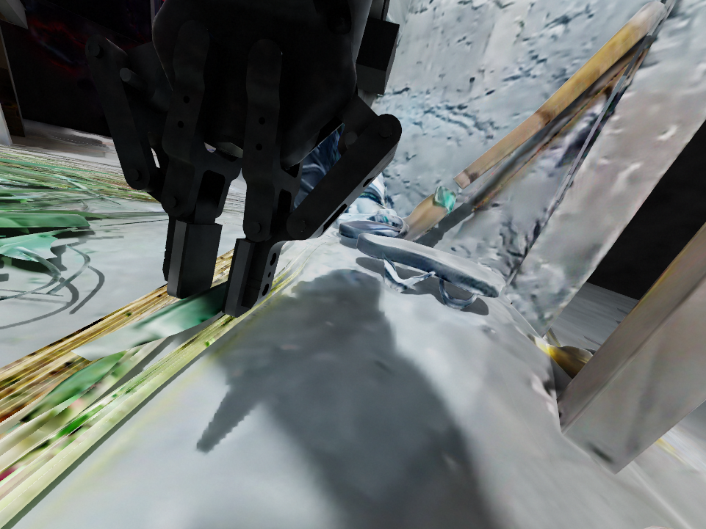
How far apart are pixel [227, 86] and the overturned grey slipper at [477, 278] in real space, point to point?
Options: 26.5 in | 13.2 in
13.2 in
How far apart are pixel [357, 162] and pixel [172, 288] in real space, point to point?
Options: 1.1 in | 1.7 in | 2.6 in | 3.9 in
3.9 in
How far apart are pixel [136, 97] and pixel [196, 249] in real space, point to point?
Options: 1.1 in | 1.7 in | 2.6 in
2.6 in
